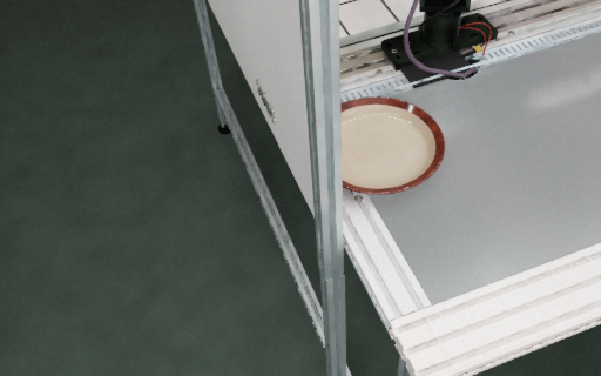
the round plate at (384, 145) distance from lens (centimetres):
97
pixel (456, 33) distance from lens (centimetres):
109
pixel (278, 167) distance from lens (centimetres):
202
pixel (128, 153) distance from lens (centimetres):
210
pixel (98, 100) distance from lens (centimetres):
228
